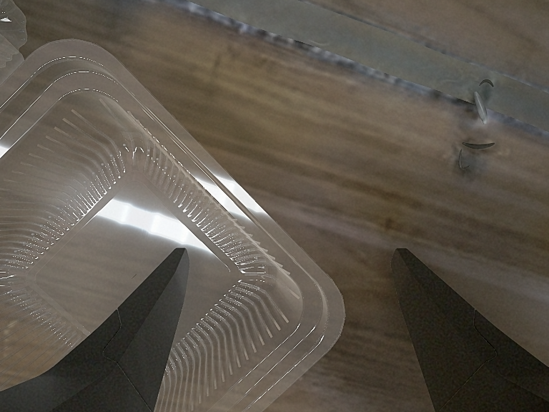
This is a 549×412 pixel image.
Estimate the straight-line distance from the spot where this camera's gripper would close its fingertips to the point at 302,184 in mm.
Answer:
34

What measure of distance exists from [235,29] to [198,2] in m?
0.019

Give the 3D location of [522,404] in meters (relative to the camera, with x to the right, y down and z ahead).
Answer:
(0.055, 0.044, 0.068)

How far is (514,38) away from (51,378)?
21.0 cm

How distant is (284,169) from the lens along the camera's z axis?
0.458 ft

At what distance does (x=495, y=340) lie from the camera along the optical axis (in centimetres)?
8.5

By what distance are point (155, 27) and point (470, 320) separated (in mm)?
159

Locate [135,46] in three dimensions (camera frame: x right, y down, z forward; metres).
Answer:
(-0.059, -0.068, 0.130)

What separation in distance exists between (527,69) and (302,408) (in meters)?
0.195

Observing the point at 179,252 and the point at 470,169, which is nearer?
the point at 179,252

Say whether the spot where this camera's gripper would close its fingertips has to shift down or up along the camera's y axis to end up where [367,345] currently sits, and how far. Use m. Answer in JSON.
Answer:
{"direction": "down", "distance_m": 0.049}

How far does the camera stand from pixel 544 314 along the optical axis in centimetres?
15.6

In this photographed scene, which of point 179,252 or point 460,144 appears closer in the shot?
point 179,252

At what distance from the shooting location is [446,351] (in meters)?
0.094

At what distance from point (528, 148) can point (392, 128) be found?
6.7 centimetres

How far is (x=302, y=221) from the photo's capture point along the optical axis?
0.143 meters

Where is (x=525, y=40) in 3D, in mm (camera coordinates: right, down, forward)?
(114, -75, 139)

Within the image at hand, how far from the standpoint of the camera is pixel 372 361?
154mm

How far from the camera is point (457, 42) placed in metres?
0.137

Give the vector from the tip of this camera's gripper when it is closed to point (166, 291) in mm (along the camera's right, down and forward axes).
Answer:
(-44, 8, -23)

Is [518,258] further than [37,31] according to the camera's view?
Yes

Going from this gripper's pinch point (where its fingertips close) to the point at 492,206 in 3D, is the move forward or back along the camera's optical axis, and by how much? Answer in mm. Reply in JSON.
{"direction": "forward", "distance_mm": 20}

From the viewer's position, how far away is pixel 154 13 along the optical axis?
0.422 feet

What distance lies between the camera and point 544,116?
14.3 cm
